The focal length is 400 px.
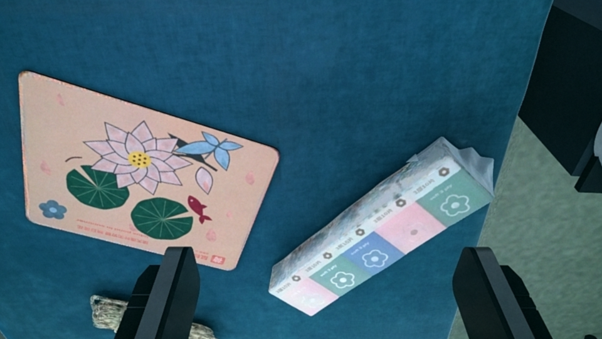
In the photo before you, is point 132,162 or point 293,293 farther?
point 293,293

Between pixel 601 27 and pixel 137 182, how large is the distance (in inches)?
20.31

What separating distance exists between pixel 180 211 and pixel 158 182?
45mm

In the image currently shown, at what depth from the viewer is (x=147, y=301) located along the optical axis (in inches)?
4.21

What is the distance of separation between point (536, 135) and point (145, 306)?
0.527 meters

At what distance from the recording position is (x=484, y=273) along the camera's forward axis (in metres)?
0.114

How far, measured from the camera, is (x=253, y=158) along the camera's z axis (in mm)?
425

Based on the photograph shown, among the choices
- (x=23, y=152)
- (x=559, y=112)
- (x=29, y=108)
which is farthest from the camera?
(x=559, y=112)

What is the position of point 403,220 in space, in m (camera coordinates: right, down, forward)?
(0.107, 0.053, 0.419)

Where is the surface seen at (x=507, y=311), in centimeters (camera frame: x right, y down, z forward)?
(5.4, 3.7, 10.4)

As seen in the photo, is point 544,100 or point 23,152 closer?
point 23,152

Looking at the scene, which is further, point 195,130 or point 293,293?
point 293,293

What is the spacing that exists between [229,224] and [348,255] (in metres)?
0.145

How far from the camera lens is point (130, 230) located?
48.9 cm

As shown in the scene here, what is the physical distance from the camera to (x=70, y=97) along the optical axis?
0.387m

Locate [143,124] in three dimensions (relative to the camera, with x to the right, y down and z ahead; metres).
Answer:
(-0.158, -0.045, 0.403)

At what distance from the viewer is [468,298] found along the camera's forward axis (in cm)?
12.2

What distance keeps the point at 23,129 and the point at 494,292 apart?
455mm

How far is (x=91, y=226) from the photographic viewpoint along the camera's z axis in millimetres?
487

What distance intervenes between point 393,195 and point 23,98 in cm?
37.4

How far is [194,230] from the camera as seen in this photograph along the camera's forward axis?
0.488 metres

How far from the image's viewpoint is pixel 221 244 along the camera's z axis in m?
0.502

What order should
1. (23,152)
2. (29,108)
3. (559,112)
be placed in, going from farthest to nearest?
(559,112) > (23,152) > (29,108)
